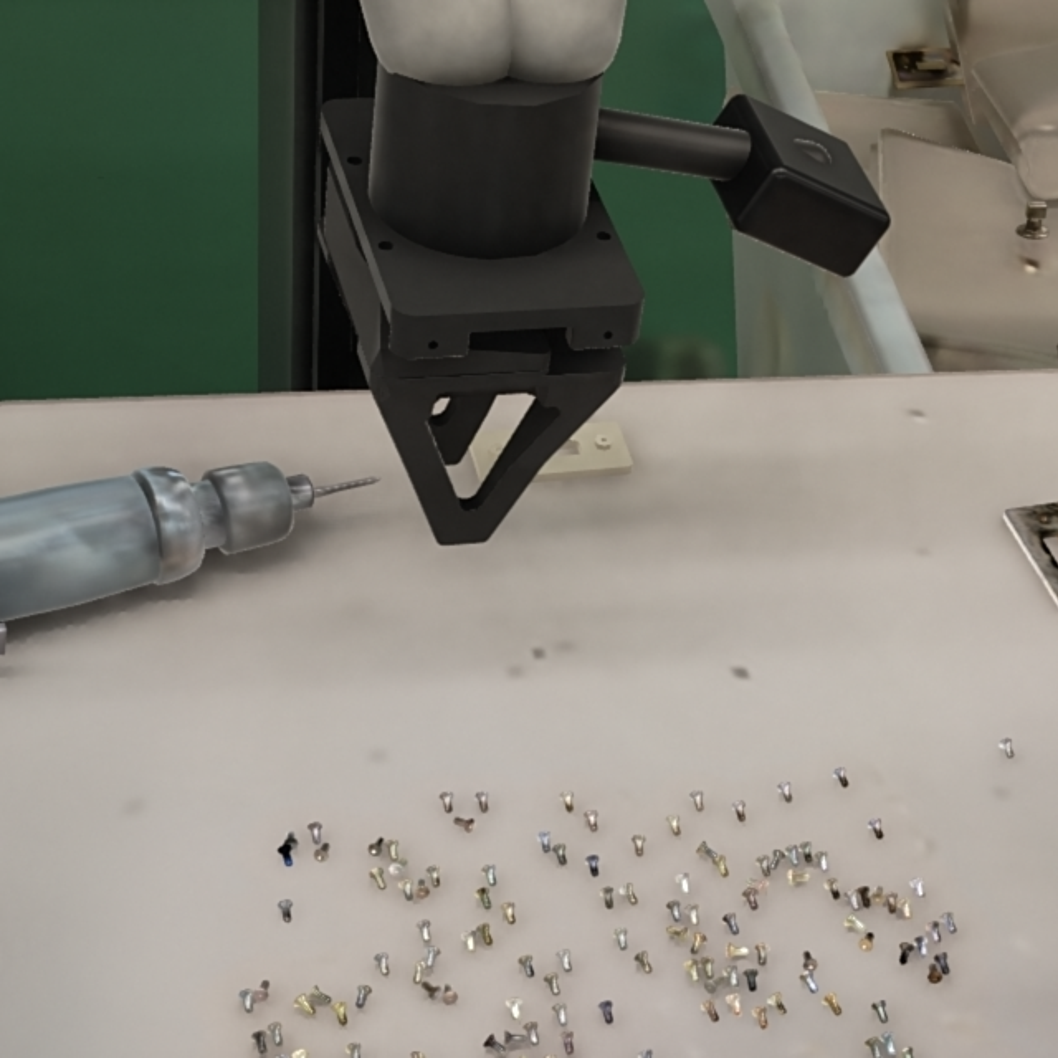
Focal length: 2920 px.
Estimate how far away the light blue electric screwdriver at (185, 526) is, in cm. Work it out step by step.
Actual size: about 2.9 cm
Opposite edges: (173, 469), (195, 570)
Apparent size = sqrt((195 - 173)^2 + (570 - 469)^2) = 103 px
Distance = focal length * actual size / apparent size = 2920 * 2.9 / 103 = 82.2 cm
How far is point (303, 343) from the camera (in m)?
1.40
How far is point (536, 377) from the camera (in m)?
0.75
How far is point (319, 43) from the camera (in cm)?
128.7
